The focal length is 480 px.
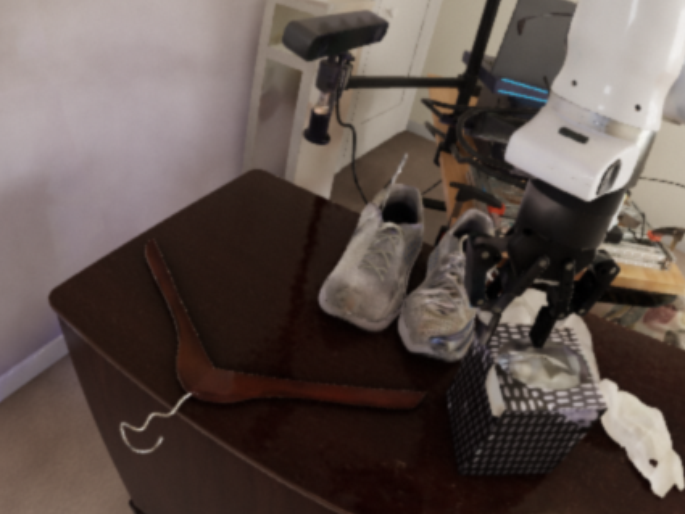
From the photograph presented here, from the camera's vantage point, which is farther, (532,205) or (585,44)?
(532,205)

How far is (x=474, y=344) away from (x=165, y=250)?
17.44 inches

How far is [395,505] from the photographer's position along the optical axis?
1.444 feet

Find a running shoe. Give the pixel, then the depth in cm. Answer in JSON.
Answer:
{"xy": [379, 282], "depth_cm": 63.5}

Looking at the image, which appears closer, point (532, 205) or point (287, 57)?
point (532, 205)

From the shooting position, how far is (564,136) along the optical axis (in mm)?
273

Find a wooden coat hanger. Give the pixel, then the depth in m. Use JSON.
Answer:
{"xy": [236, 387], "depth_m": 0.507}

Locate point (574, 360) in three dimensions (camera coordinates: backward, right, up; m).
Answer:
(-0.477, 0.248, -0.120)

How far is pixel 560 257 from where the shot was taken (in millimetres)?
360

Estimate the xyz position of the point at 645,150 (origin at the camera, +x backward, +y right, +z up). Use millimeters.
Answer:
(-278, 207, 68)

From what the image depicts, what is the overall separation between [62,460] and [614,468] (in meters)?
1.27

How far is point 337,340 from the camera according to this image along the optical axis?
0.61m

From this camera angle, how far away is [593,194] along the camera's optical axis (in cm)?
25.5

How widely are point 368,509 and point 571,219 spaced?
1.084 feet

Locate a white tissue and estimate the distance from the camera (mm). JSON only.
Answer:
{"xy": [640, 445], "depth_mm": 510}

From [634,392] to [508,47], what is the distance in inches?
32.52

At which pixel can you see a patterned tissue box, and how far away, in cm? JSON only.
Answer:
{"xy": [521, 389], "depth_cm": 41.6}

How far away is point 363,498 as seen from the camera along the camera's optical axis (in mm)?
442

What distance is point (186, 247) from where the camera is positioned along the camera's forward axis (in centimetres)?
68.6

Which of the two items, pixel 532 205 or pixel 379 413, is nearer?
pixel 532 205

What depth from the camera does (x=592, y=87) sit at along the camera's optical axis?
0.879ft
